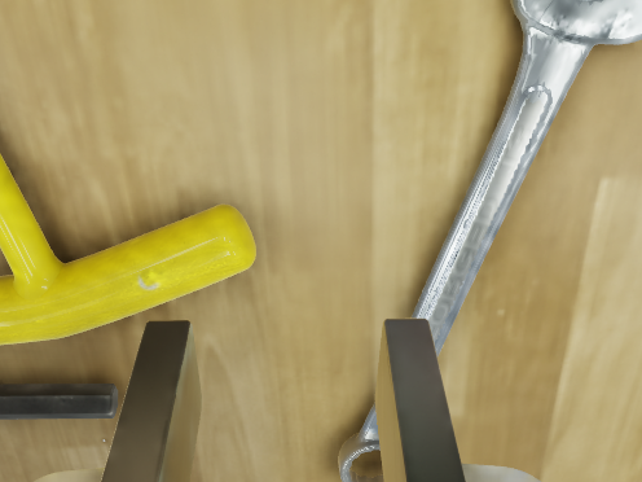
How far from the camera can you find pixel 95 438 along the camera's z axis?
0.638 feet

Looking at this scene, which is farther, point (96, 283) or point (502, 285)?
point (502, 285)

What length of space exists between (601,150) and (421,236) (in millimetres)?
46

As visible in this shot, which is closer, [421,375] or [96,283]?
[421,375]

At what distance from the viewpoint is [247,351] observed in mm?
179

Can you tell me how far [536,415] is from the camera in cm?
19.6

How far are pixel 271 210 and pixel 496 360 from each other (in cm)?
7.9

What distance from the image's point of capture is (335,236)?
0.530ft

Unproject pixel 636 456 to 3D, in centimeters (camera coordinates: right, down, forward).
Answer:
(9.8, 6.7, 20.6)

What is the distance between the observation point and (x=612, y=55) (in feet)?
0.462

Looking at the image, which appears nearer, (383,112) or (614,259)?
(383,112)

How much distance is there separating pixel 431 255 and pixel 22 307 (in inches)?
3.95

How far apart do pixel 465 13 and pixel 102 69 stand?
0.078m

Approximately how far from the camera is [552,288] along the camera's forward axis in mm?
172

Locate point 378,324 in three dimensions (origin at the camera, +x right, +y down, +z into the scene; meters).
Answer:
(0.016, 0.023, 0.176)

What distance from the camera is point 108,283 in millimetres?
147

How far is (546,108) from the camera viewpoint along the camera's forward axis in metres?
0.141
